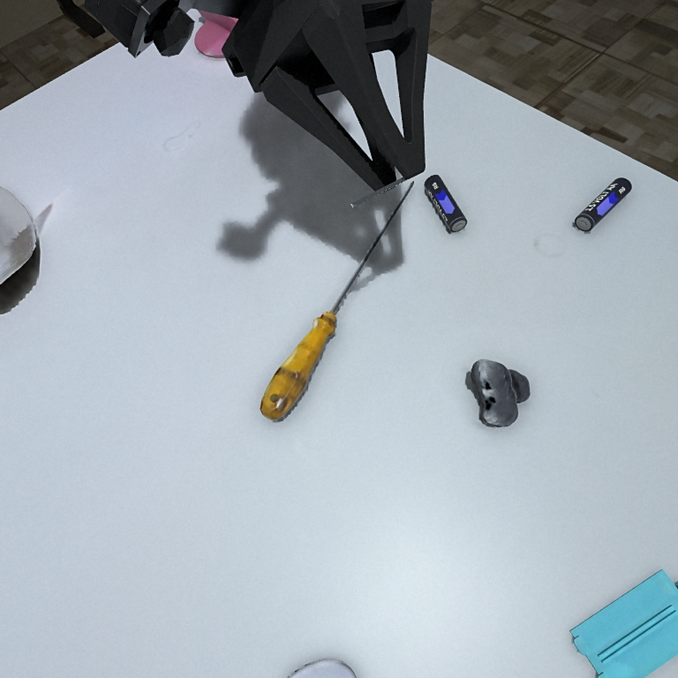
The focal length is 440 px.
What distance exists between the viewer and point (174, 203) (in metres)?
0.38

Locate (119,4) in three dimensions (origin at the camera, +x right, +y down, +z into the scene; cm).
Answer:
(-7.6, -11.5, 15.3)

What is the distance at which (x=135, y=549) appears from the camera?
0.26 m

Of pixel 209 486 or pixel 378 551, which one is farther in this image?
pixel 209 486

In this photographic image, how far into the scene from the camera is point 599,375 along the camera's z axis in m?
0.28

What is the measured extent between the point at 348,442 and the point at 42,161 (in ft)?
1.32

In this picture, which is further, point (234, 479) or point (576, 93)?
point (576, 93)

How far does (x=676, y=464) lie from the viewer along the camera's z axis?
0.825ft

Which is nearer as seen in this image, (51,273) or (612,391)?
(612,391)

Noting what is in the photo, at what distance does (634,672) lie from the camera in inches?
8.34

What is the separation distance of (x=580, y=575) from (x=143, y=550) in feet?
0.80

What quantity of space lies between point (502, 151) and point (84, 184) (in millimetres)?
371

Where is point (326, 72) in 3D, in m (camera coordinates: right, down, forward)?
(-0.006, -0.135, 0.224)

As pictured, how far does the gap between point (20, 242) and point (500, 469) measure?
0.40m

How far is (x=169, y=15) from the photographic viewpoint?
0.16 m

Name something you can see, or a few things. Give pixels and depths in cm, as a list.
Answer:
- yellow screwdriver (274, 400): 28.3 cm

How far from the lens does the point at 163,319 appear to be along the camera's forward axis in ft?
1.08

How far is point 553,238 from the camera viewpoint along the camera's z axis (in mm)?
327
